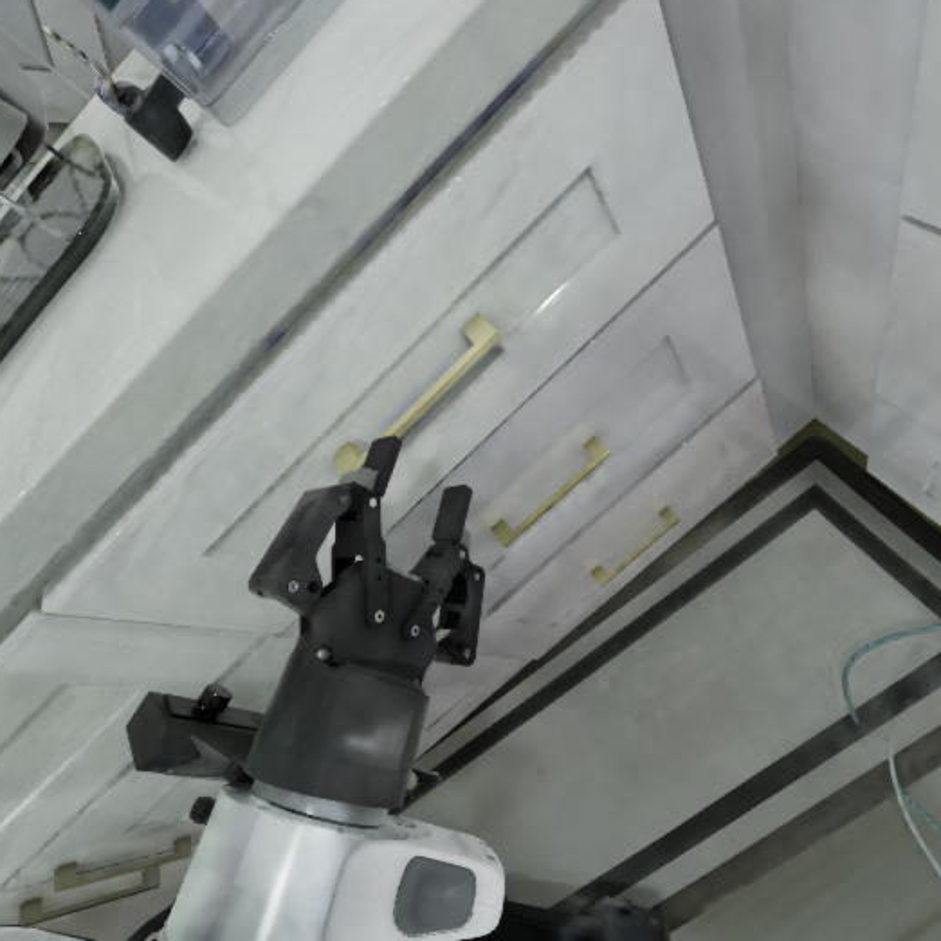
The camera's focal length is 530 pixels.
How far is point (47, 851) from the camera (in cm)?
53.7
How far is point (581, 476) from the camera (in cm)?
53.6
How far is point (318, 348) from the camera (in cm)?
31.8
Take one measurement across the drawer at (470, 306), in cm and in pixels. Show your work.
Real span ~ 51.7 cm
Endpoints: (169, 623), (681, 86)
Span in pixels = sqrt((681 - 169)**2 + (623 - 86)**2) = 742 px
